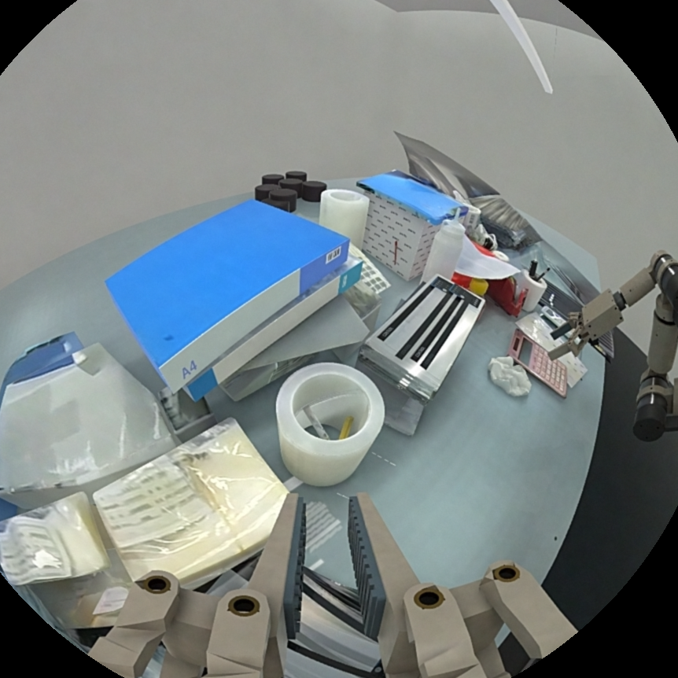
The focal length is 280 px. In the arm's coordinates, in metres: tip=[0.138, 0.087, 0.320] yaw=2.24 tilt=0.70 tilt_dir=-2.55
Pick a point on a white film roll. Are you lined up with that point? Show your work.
White film roll: at (337, 463)
Going straight down, the gripper lands at: (305, 540)
Error right in the picture ≈ 0.026 m
Error up in the picture ≈ 0.074 m
Picture right, in the arm's axes = (cos(yaw), sin(yaw)) = (cos(2.24), sin(2.24)) = (-0.620, 0.784)
Picture up, in the arm's axes = (-sin(yaw), cos(yaw)) = (-0.784, -0.620)
Move = error right × picture right + error up × picture up = 0.026 × (-0.620, 0.784) + 0.074 × (-0.784, -0.620) = (-0.074, -0.025) m
Goal = tip + move = (0.138, 0.087) + (-0.074, -0.025) = (0.064, 0.062) m
Length of the move = √((-0.074)² + (-0.025)²) = 0.078 m
Lined up (within 0.02 m)? 0.078 ≥ 0.02, so no
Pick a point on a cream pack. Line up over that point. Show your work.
Cream pack: at (70, 519)
Going straight down, the gripper lands at: (305, 540)
Error right in the picture ≈ -0.238 m
Error up in the picture ≈ -0.041 m (measured parallel to the ground, though from here the point appears above the landing spot)
Picture right, in the arm's axes = (cos(yaw), sin(yaw)) = (cos(2.24), sin(2.24)) = (-0.620, 0.784)
Picture up, in the arm's axes = (-sin(yaw), cos(yaw)) = (-0.784, -0.620)
Move = error right × picture right + error up × picture up = -0.238 × (-0.620, 0.784) + (-0.041) × (-0.784, -0.620) = (0.180, -0.161) m
Goal = tip + move = (0.138, 0.087) + (0.180, -0.161) = (0.318, -0.074) m
Length of the move = √(0.180² + (-0.161)²) = 0.241 m
Lined up to begin with (within 0.02 m)? 0.241 ≥ 0.02, so no
